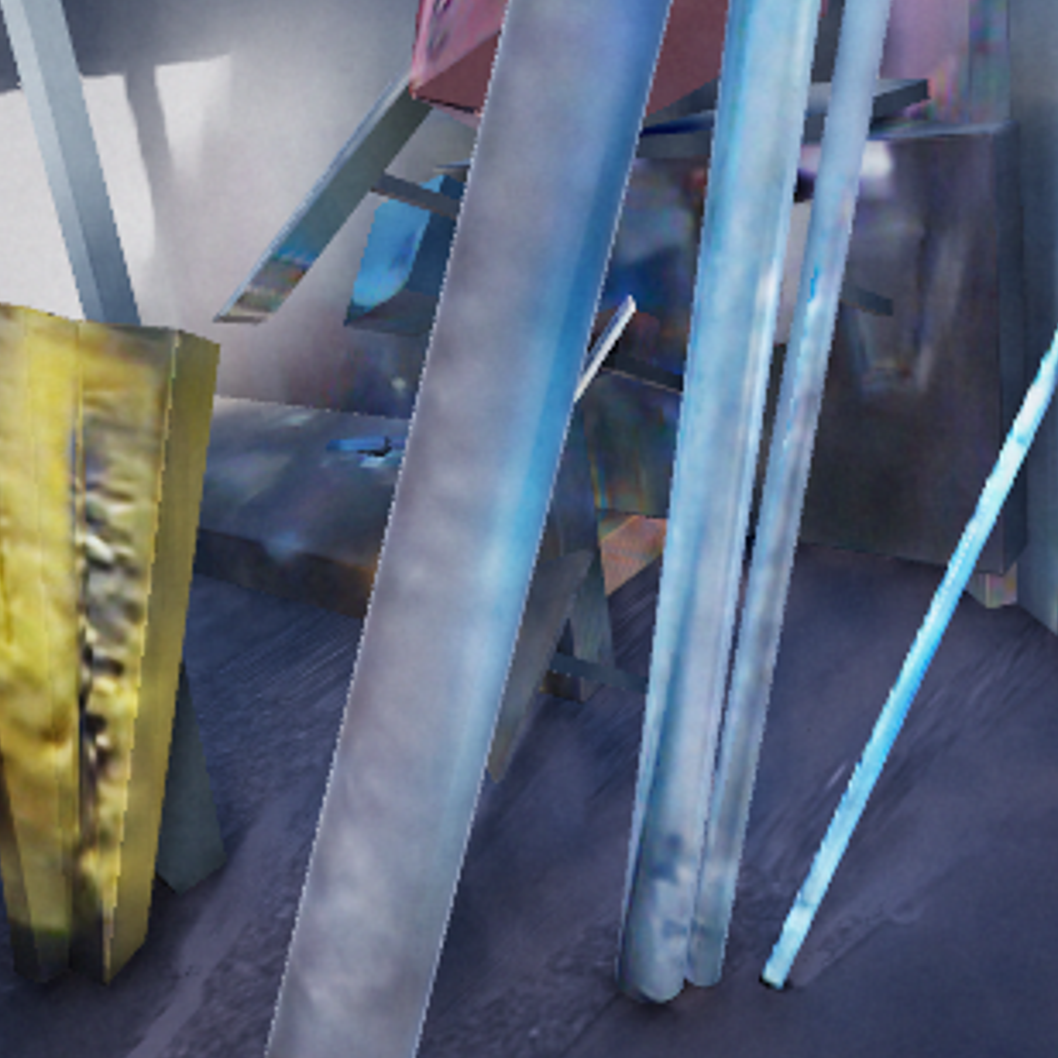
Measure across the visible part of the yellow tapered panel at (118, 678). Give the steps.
Real size ≈ 27.7 cm
Edge pixels: (69, 319), (149, 906)
Apparent size = √((149 − 69)² + (906 − 319)²) = 592 px
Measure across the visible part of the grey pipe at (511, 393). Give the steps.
Real size ≈ 4.8 cm
Edge pixels: (422, 372), (573, 409)
Apparent size = √((573 − 422)² + (409 − 372)²) = 155 px
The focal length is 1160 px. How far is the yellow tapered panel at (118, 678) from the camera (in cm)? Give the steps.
Distance from the camera = focal length × real size / apparent size = 1160 × 27.7 / 592 = 54.3 cm
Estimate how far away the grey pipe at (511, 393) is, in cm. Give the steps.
Distance from the camera = focal length × real size / apparent size = 1160 × 4.8 / 155 = 35.9 cm
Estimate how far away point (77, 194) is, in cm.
103.5
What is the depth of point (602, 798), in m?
0.602
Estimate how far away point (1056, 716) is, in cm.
61.5
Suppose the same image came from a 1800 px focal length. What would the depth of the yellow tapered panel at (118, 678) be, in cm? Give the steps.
Distance from the camera = focal length × real size / apparent size = 1800 × 27.7 / 592 = 84.2 cm
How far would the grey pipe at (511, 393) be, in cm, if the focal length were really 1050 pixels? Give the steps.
Distance from the camera = focal length × real size / apparent size = 1050 × 4.8 / 155 = 32.5 cm
